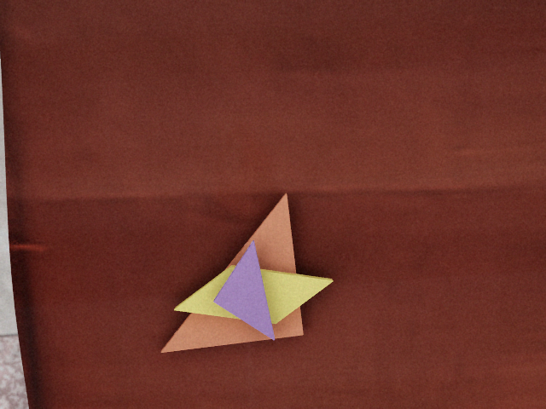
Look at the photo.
### How far does point x=209, y=324 lie from the point of view of this shot? Report lengths in meters. Leave out the unit.
0.33

### From this vantage point, how far off is point x=236, y=293? Report lengths in meters. Leave out the unit.
0.32

### Let me know the depth of point x=246, y=304. Report lengths in meters. Leave out the unit.
0.32

### In three-dimensional space, how far apart are point x=209, y=324 and point x=283, y=267? Report lengths in meters. Leave out the unit.
0.05

### Distance between point x=321, y=279 and point x=236, y=293 please
Report lengths in meters. Leave out the unit.
0.04

### please estimate depth for point x=263, y=312
Report lengths in meters. Leave out the unit.
0.32

### Depth of point x=205, y=342 from the viewer? Report lengths in meters. Leave out the unit.
0.33

